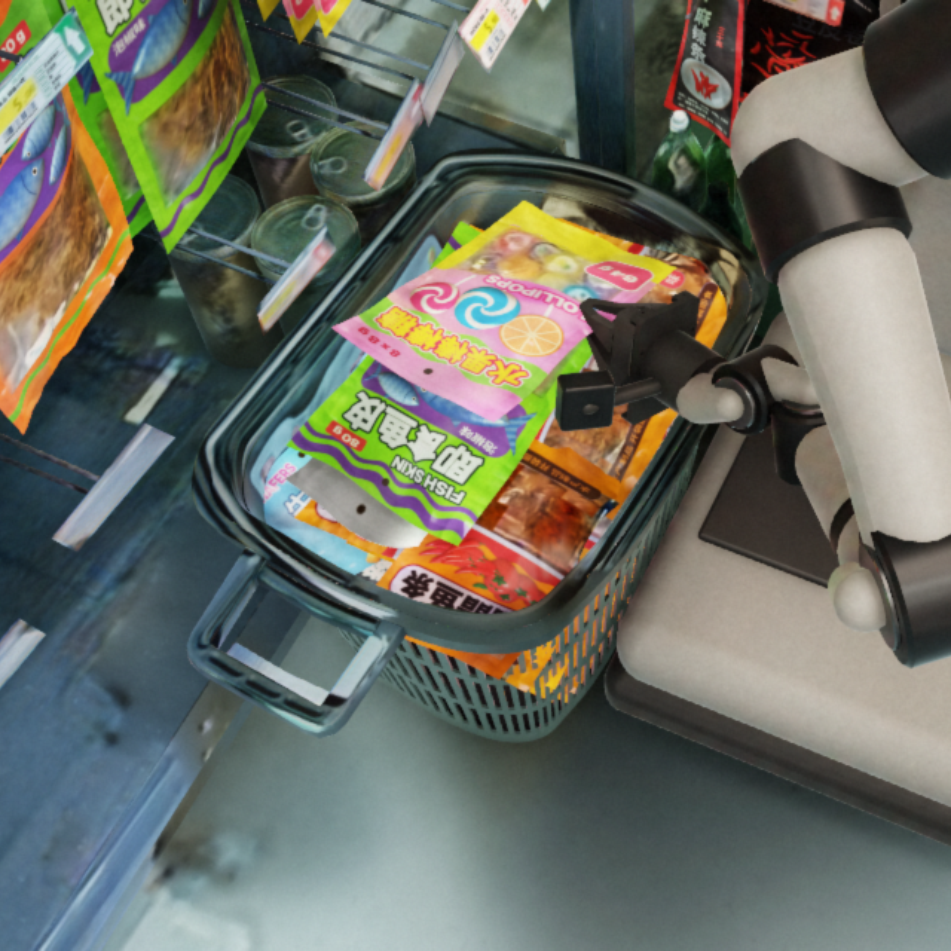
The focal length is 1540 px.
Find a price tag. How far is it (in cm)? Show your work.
Position in the image: (381, 162)
Endpoints: (371, 187), (420, 96)
Span in the image = √((420 - 371)² + (187 - 96)²) = 103 px
True span ≈ 9.3 cm
Distance from the camera = focal length × true span / span in the image = 1540 × 9.3 / 103 = 139.0 cm
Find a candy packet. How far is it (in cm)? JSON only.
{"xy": [486, 345], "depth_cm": 122.9}
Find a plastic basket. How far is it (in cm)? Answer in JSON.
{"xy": [381, 269], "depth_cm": 141.1}
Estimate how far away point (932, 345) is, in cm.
85.4
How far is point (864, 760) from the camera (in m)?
1.425
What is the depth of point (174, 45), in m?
1.147
